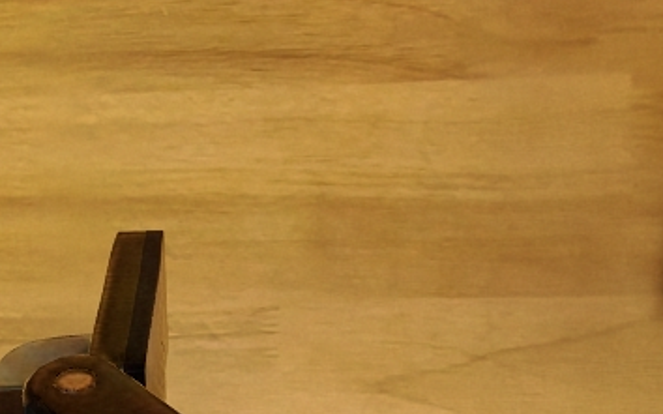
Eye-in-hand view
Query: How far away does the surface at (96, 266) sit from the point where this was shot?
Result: Roughly 35.6 cm.
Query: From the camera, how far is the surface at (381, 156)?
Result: Roughly 33.9 cm.
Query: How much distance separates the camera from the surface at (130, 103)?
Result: Roughly 33.1 cm.
